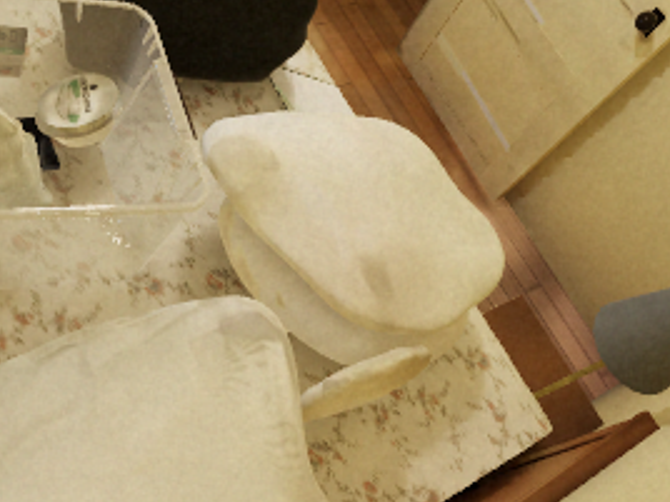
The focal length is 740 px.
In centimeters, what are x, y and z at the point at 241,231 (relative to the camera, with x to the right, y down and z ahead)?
(-15.8, -3.2, 122.7)

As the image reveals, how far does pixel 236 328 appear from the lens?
106.0 cm

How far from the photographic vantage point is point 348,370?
1.09 m

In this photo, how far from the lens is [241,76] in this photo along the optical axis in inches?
58.50

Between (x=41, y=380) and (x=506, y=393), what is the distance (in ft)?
2.89

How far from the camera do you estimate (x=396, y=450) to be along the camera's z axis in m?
1.27

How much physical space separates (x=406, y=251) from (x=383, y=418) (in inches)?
12.34

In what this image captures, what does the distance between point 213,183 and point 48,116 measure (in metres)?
0.33

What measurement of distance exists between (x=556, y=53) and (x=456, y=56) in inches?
16.28

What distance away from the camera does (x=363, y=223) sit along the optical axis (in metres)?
1.18

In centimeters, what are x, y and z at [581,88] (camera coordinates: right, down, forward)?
(74.7, -48.8, 239.4)

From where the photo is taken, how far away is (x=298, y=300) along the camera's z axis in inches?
46.92

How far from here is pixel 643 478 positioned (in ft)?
3.24

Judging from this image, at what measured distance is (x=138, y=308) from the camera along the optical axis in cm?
117.6

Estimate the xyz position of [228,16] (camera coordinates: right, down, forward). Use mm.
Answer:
(-194, -416, 1364)

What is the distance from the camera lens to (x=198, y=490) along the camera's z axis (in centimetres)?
85.8
